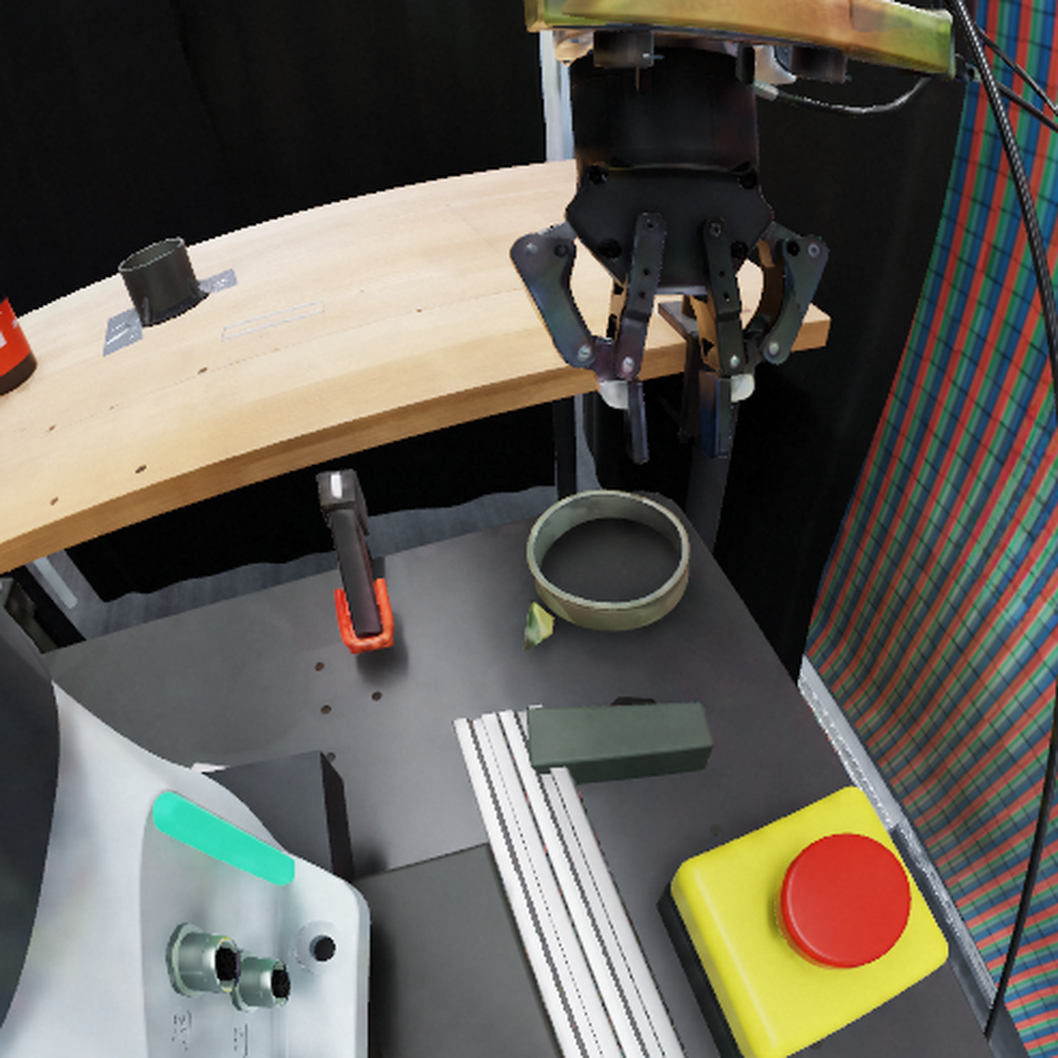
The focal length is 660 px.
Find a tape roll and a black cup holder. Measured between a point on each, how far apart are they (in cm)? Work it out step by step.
Tape roll: pixel (573, 510), depth ≈ 35.6 cm
Black cup holder: pixel (160, 272), depth ≈ 56.7 cm
Offset across the image ≈ 49.9 cm
Depth offset = 56.7 − 35.6 = 21.1 cm
Straight-line distance = √(offset across the image² + depth offset²) = √(49.9² + 21.1²) = 54.2 cm
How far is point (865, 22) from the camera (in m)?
0.126
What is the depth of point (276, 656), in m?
0.322
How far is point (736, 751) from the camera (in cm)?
27.1
